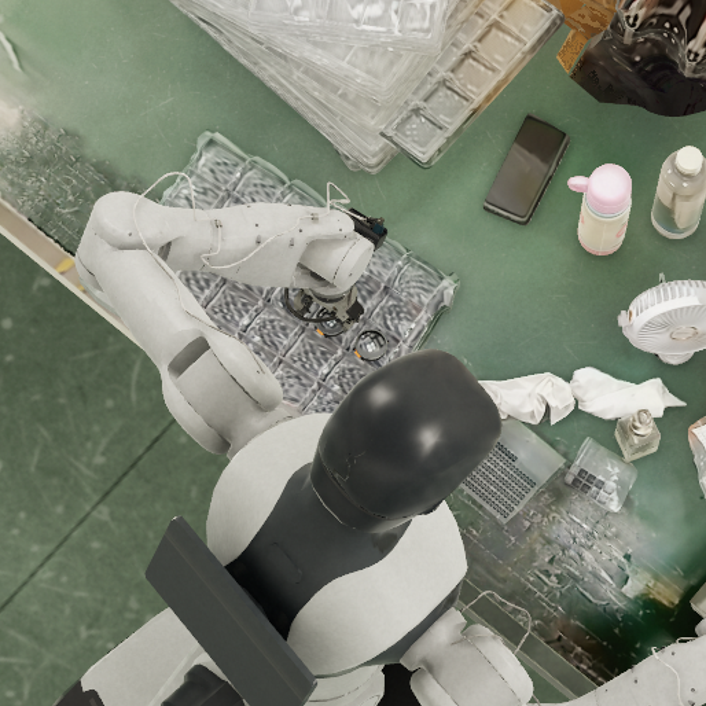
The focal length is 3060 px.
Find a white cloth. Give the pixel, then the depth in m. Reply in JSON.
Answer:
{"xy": [606, 393], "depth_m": 4.417}

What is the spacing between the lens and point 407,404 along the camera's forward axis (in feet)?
11.40

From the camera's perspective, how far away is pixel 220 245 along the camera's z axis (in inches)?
160.22

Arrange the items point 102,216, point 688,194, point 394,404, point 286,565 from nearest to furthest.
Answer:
point 394,404 < point 286,565 < point 102,216 < point 688,194

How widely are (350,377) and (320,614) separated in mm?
767

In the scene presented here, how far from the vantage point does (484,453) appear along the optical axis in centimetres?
356.4

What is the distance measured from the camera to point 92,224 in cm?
399.2

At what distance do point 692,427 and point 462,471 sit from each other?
90.3 cm

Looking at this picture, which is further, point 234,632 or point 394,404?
point 234,632

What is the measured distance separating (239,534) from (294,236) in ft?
1.71

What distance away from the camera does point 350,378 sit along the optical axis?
173.95 inches

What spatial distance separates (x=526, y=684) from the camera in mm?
3741

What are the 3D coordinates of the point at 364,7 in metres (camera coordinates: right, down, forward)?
(0.017, -0.497, 4.398)

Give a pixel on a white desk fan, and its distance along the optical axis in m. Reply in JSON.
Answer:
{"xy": [688, 326], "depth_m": 4.297}

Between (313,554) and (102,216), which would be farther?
(102,216)

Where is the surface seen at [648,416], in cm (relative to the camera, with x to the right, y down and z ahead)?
(41.6, 9.0, 430.1)

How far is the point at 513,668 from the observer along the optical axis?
372.7 cm

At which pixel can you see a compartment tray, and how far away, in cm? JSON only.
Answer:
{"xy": [507, 30], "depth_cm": 447.8}

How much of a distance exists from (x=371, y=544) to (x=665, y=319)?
797 millimetres

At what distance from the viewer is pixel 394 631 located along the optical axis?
370.6 cm
